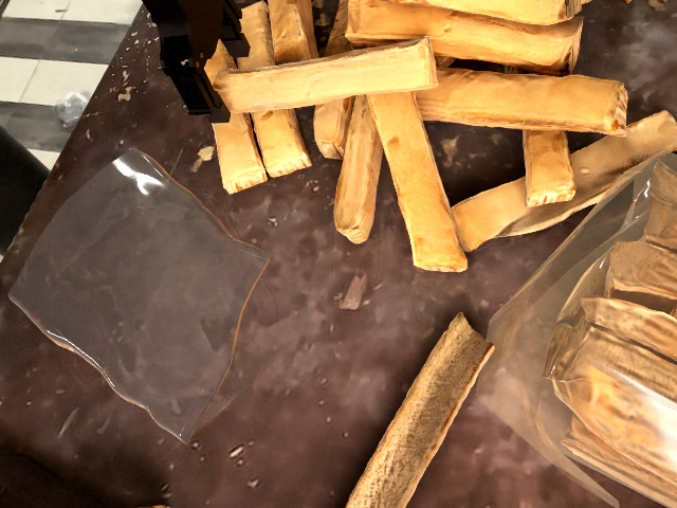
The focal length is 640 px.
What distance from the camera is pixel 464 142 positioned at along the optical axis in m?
0.518

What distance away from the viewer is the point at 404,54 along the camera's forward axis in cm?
45.6

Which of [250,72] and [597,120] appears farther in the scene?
[250,72]

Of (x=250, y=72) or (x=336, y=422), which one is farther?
(x=250, y=72)

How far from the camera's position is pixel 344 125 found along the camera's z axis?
1.697ft

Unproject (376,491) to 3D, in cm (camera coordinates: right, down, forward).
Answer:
(2.3, 14.7, 39.5)

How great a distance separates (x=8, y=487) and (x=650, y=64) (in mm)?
590

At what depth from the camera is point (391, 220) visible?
1.639ft

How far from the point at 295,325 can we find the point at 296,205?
0.102 metres

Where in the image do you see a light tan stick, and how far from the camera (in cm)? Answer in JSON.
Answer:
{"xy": [296, 82], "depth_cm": 49.3}

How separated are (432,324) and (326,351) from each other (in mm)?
79

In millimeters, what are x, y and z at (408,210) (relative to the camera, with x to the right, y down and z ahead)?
(51, -32, 467)

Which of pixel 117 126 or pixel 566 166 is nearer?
pixel 566 166

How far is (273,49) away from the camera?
1.888ft

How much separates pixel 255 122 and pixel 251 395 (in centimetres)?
22.7

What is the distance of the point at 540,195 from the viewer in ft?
1.458

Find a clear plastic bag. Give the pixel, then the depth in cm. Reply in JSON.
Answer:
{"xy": [147, 282], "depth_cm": 46.6}

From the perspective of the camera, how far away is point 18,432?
480mm

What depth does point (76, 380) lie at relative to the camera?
1.607ft
